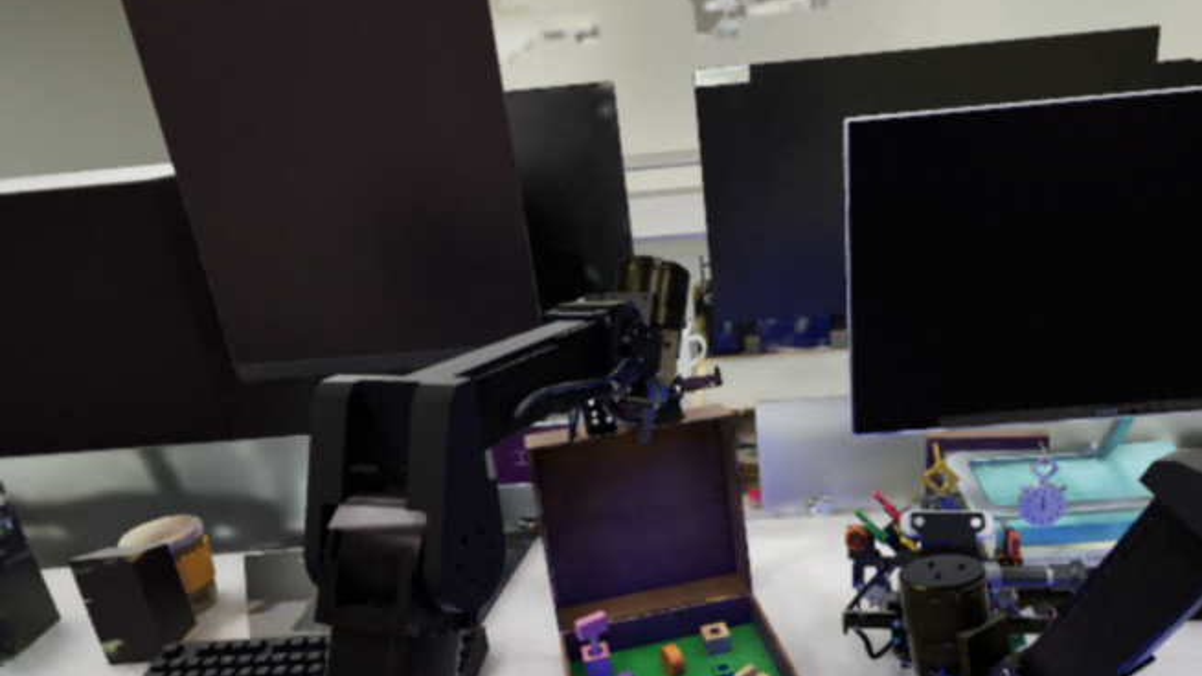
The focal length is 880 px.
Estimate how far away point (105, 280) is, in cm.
116.4
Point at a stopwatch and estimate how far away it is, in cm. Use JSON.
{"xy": [1037, 507], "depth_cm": 82.1}
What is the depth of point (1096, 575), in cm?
50.9
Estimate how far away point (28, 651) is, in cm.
104.8
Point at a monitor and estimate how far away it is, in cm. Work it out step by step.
Position in the image: (1171, 256)
Edges: (1116, 93), (1146, 416)
Size in pixels = √((1146 − 1116)² + (416 − 93)²) = 324 px
True size ≈ 33.0 cm
Distance = focal length × true size ÷ size in pixels = 880 × 33.0 ÷ 324 = 89.6 cm
